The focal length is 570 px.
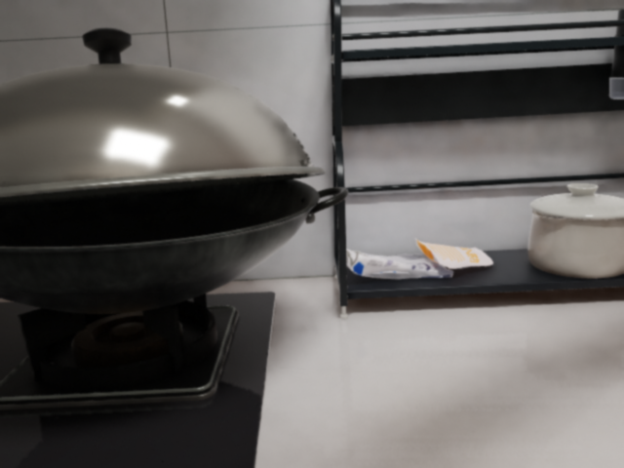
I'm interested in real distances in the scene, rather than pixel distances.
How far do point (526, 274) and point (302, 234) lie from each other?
1.119ft

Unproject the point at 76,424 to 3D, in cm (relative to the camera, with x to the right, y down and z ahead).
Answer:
(-21.8, 17.7, 53.2)

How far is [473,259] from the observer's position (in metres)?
0.819

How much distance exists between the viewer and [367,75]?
0.859m

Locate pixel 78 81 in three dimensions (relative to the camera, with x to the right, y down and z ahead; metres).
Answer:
(-0.184, -0.121, 0.453)

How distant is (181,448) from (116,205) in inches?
16.18

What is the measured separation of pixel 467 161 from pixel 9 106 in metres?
0.657

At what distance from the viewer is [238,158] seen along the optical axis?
0.459 metres

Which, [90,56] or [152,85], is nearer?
[152,85]

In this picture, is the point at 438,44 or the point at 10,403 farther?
the point at 438,44

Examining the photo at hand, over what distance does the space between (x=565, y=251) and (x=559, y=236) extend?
0.021 metres

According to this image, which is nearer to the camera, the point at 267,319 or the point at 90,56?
the point at 267,319

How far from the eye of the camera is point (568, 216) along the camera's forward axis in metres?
0.745

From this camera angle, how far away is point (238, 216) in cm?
76.2

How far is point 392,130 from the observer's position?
87.9 centimetres

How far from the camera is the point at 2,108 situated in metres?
0.434

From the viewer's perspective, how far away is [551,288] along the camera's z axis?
0.757 metres
